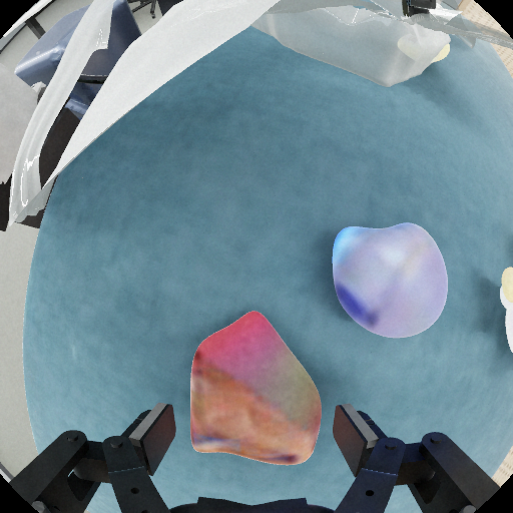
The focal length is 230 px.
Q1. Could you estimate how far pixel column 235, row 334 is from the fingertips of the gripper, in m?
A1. 0.049 m

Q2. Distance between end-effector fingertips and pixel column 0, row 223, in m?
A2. 0.303 m

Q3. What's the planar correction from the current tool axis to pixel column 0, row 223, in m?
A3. Left 0.275 m, up 0.125 m

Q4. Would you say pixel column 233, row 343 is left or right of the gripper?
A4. Left

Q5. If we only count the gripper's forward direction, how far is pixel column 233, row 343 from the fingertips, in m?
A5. 0.006 m

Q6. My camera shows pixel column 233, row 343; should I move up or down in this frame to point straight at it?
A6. Up

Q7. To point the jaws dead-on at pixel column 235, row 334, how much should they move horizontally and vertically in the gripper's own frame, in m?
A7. Left 0.010 m, up 0.047 m

